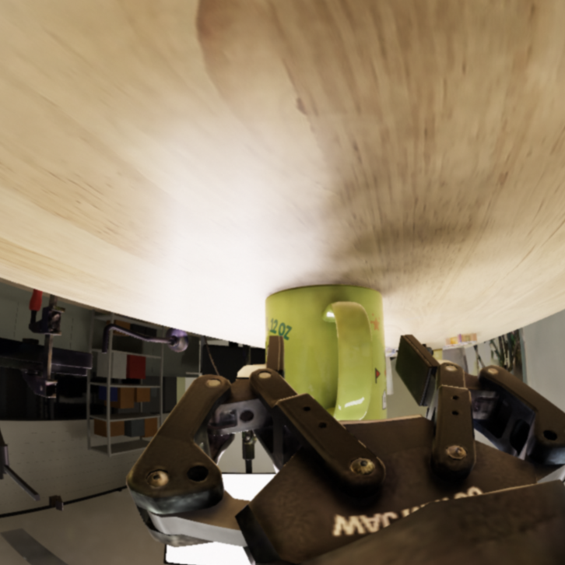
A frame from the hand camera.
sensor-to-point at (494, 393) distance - 0.106 m.
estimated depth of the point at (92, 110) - 0.058 m.
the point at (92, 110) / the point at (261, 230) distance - 0.078 m.
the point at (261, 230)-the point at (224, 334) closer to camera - The point at (261, 230).
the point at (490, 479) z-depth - 0.060 m.
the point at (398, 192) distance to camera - 0.097 m.
